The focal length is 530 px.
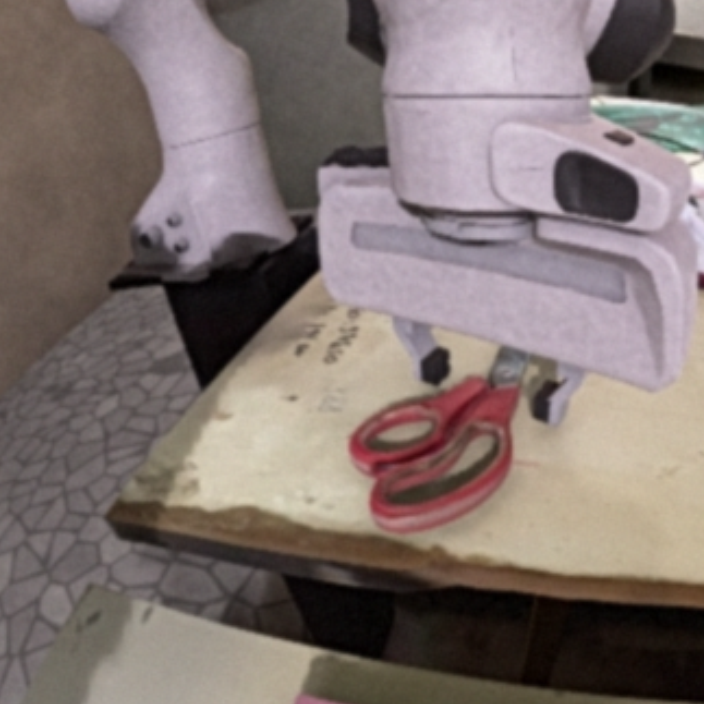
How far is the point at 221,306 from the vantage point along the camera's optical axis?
0.595 m

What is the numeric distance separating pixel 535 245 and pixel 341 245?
0.111m

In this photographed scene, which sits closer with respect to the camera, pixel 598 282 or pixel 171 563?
pixel 598 282

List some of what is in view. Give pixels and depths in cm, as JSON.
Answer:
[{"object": "red handled scissors", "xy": [469, 417], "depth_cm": 26.7}]

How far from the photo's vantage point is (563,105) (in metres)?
0.178

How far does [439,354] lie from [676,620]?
1103 mm

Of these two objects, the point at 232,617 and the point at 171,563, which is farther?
the point at 171,563

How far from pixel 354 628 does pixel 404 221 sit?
895mm

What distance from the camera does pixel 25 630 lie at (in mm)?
1221

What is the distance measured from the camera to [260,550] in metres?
0.232

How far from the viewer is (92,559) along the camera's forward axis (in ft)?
4.672

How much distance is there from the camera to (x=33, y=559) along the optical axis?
1466mm

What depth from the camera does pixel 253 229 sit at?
0.565m

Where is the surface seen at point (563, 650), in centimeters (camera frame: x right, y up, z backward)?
(45.3, -63.0, -94.8)

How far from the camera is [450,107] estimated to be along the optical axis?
182 millimetres

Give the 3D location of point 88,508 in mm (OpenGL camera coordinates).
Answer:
(-918, -481, -1624)

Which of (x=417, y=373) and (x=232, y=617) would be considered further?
(x=232, y=617)

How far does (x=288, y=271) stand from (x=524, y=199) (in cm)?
43.7
